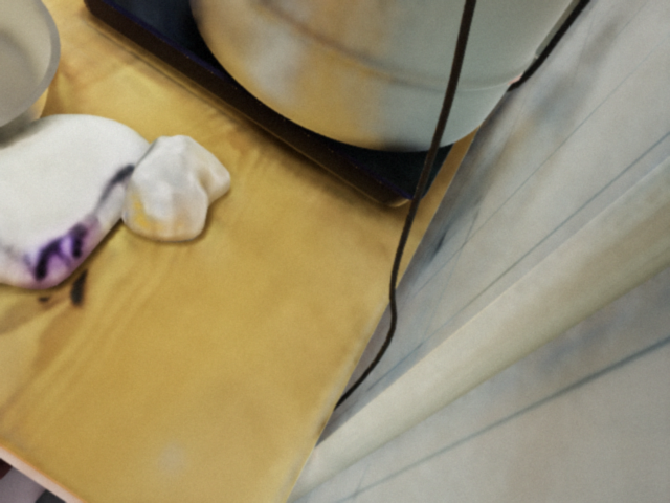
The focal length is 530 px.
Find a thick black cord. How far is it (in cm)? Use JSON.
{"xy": [556, 37], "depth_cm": 55.3}
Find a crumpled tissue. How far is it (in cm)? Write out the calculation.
Position in the image: (182, 183)
Edge pixels: (135, 167), (206, 212)
Size in pixels = √((206 − 135)² + (212 − 167)²) = 84 px
True size ≈ 5.7 cm
Depth = focal length × true size ÷ size in pixels = 530 × 5.7 ÷ 84 = 36.0 cm
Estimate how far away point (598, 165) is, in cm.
23.3
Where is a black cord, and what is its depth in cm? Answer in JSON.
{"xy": [468, 8], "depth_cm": 17.0}
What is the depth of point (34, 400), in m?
0.284
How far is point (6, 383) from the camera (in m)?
0.284
